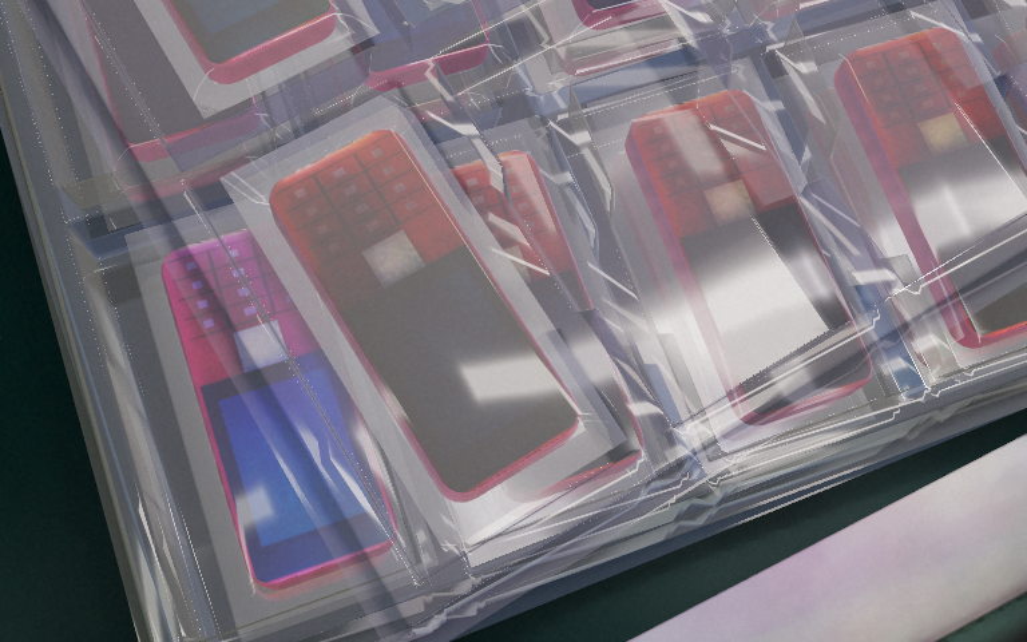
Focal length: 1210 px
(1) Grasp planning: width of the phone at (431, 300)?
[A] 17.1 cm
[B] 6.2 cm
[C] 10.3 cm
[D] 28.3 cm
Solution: B
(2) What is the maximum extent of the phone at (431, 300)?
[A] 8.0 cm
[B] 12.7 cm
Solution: B
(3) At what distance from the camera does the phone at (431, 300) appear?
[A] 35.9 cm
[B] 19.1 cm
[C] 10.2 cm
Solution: A
